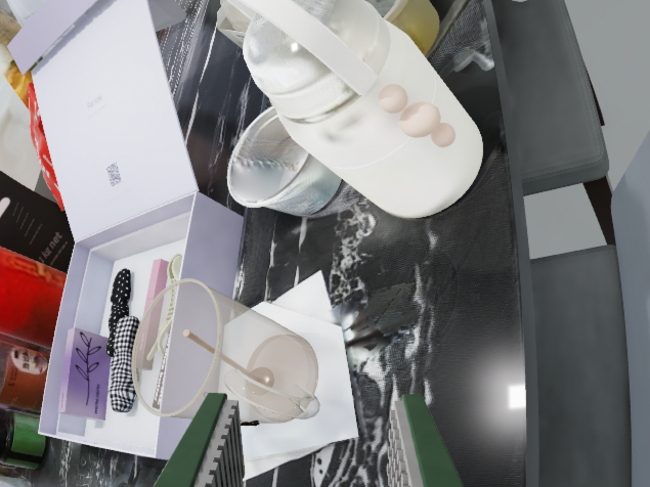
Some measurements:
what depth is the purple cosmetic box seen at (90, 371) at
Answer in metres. roughly 0.514 metres
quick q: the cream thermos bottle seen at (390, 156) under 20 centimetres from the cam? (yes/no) no
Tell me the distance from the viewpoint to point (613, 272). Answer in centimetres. roughly 54.2 centimetres
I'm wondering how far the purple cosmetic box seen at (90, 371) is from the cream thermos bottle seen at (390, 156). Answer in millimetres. roughly 398 millimetres
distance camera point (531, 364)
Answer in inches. roughly 11.9 inches
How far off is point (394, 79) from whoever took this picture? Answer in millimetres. roughly 275 millimetres
